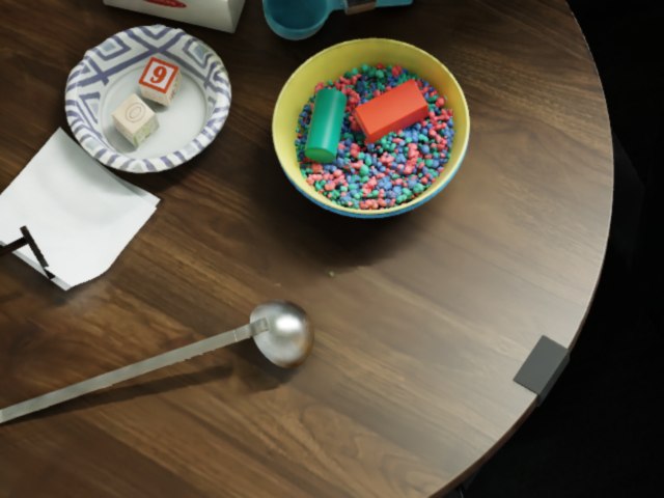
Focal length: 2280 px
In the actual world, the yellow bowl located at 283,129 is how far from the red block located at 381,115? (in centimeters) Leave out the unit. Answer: 9
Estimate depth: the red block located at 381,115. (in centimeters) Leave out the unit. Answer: 202
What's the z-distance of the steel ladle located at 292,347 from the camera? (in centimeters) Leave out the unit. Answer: 198
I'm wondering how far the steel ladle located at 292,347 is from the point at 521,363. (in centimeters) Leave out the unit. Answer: 20
